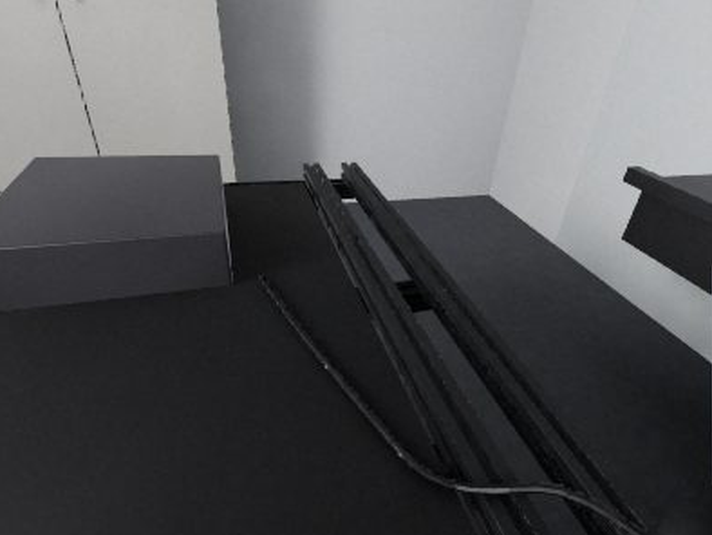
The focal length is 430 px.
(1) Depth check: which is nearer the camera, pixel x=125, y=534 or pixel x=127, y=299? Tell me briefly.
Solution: Closer: pixel x=125, y=534
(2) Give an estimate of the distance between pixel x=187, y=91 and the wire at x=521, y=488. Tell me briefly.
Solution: I get 168.6 cm.
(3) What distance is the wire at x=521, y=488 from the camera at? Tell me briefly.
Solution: It's about 25.3 cm away.
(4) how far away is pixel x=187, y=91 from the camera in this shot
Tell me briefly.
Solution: Looks like 159.1 cm.
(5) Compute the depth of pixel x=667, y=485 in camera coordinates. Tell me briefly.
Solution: It's about 107.3 cm away.
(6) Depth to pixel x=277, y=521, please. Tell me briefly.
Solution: Close to 28.2 cm.
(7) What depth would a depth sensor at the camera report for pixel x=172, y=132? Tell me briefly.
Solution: Somewhere near 165.1 cm.
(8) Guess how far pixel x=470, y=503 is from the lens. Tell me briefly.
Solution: About 28.9 cm.
